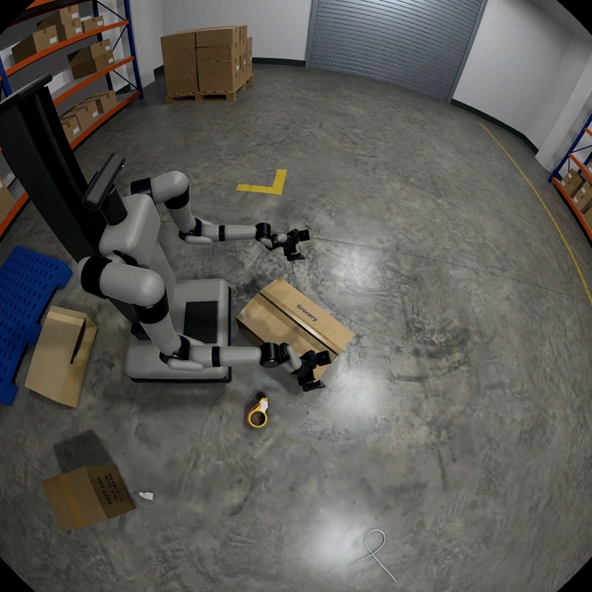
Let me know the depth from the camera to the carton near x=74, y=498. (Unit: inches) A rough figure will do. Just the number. 24
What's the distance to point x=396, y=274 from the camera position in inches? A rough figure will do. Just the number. 63
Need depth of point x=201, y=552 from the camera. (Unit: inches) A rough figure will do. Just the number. 30
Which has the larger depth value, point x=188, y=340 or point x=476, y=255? point x=476, y=255
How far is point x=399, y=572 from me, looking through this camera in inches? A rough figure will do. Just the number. 29
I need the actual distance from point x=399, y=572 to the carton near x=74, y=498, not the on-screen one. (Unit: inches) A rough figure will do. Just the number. 58
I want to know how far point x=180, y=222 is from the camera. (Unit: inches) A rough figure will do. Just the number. 33
